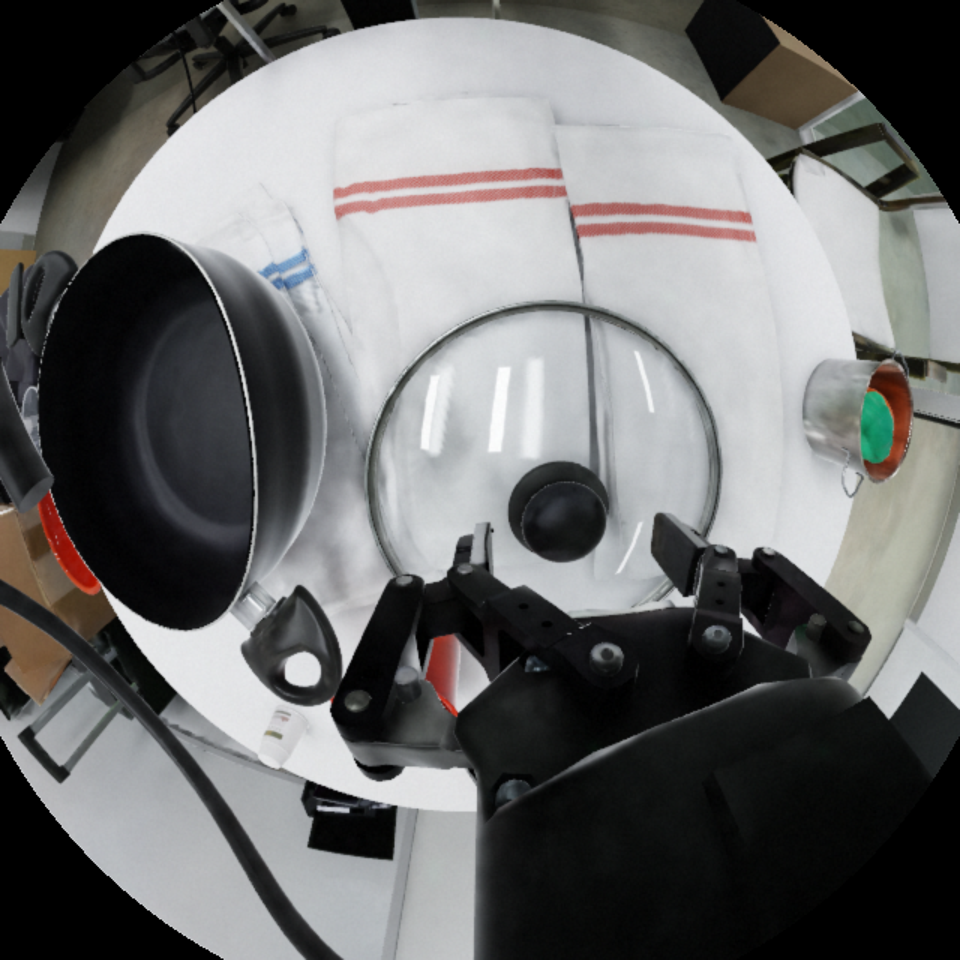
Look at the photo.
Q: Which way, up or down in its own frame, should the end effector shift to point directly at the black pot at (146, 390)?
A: up
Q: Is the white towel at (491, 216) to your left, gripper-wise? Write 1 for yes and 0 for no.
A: 1
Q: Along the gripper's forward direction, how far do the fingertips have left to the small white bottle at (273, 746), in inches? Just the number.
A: 0.9
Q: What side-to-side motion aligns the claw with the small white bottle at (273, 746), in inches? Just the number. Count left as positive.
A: 10.1
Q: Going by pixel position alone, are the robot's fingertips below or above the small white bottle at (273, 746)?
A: above
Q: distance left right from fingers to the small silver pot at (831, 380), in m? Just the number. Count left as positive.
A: -0.220
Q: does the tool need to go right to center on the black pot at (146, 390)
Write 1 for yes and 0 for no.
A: 0
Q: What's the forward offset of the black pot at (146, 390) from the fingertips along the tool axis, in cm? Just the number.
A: 8.0
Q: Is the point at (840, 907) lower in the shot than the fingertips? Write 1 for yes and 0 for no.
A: 1
